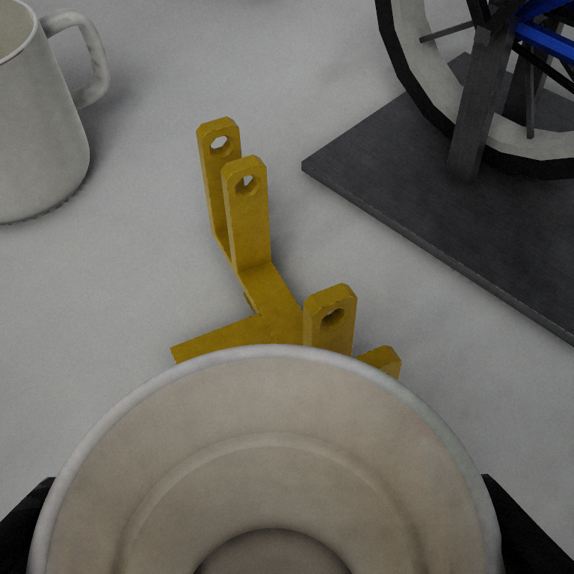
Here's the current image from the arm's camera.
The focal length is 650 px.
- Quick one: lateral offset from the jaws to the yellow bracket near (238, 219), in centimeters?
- 1.8 cm left
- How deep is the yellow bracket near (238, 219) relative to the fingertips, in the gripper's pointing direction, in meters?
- 0.176 m
